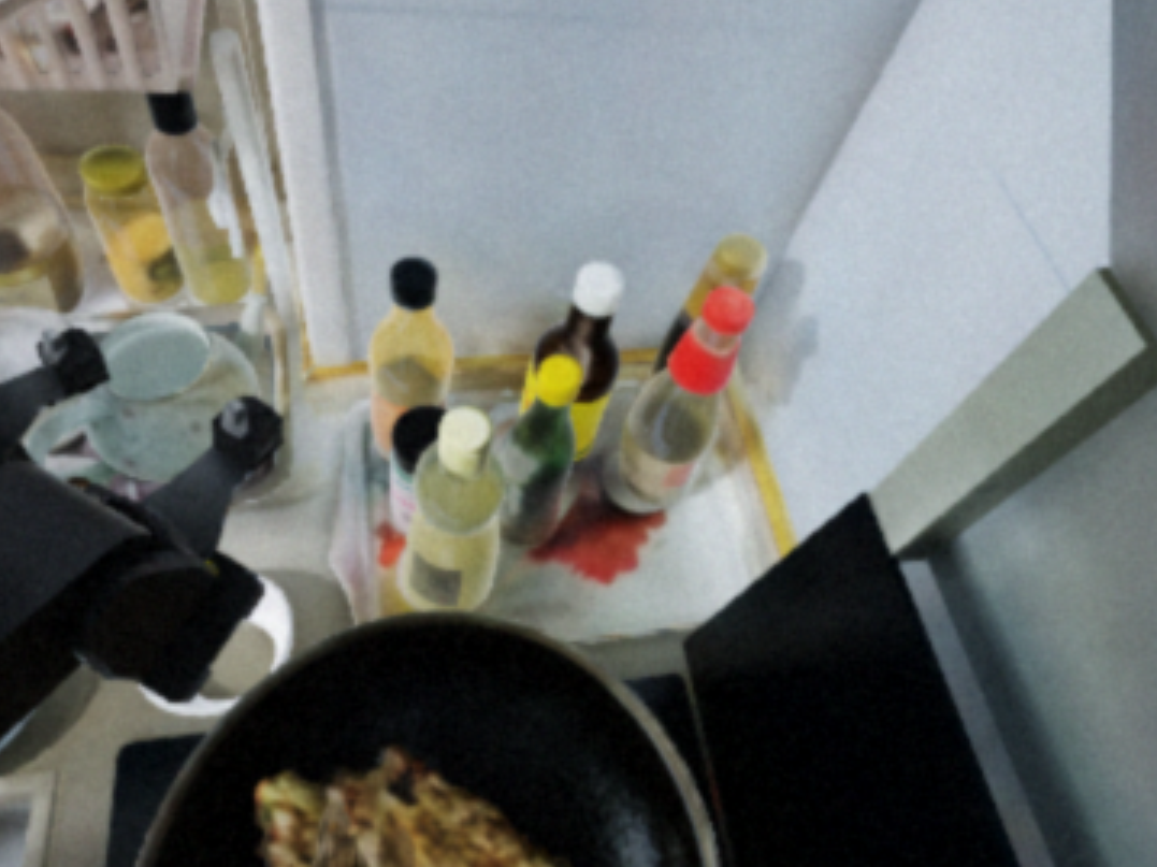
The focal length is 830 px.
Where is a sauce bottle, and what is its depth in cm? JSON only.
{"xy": [410, 359], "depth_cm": 62.1}
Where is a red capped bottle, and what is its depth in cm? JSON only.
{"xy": [662, 462], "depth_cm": 70.0}
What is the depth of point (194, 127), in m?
0.668
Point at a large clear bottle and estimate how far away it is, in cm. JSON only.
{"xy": [4, 227], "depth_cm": 68.4}
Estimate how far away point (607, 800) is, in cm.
54.6
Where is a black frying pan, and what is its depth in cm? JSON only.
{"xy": [501, 710], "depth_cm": 57.4}
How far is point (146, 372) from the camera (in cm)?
74.7
